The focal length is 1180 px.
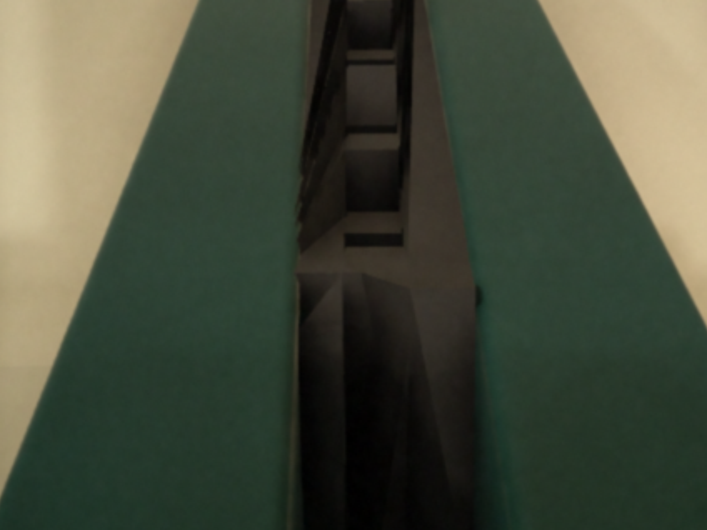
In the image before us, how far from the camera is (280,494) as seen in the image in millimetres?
29

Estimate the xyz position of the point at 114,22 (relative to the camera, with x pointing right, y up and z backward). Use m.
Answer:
(-0.018, 0.018, -0.087)

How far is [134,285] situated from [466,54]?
2.0 cm

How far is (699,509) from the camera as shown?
0.029 metres

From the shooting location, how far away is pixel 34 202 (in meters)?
0.088

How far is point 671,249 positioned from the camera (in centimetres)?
8.8

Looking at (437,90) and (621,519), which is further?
(437,90)

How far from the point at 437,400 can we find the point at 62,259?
2.26 inches

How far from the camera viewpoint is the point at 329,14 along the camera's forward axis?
55 millimetres

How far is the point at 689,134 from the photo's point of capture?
0.088 m

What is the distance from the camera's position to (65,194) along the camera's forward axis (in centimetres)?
8.8

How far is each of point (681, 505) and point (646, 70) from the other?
0.063 m

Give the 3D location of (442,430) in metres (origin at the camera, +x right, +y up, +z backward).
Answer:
(0.003, -0.005, -0.036)

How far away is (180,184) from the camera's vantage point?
41mm

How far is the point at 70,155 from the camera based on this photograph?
0.287ft

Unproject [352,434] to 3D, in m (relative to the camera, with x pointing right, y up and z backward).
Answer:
(0.000, -0.006, -0.041)
